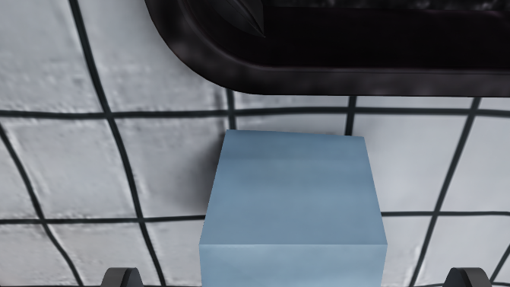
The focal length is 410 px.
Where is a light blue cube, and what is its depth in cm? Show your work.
Position in the image: (313, 249)
Edges: (200, 235), (387, 243)
Size in pixels = √((387 − 200)² + (243 − 235)²) = 187 px
Real size ≈ 4.6 cm
Depth = focal length × real size / size in pixels = 410 × 4.6 / 187 = 10.1 cm
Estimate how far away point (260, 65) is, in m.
0.078
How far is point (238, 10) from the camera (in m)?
0.084
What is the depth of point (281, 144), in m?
0.130
